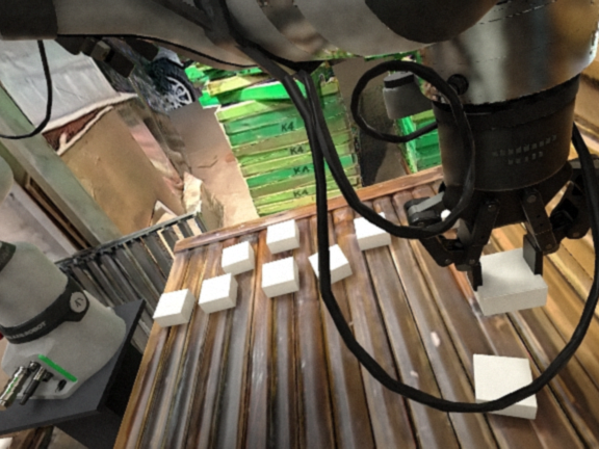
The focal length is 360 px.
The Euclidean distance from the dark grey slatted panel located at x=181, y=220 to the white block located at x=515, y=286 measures 0.75 m.
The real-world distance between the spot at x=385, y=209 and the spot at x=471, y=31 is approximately 0.44 m.
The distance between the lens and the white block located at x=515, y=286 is 0.31 m.
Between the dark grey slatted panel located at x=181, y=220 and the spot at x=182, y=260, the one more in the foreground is the spot at x=182, y=260.
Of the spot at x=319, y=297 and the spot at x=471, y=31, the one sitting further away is the spot at x=319, y=297.
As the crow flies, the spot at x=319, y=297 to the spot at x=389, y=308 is 0.10 m.
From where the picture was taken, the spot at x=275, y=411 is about 0.41 m away.
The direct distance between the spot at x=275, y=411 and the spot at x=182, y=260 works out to 0.36 m.
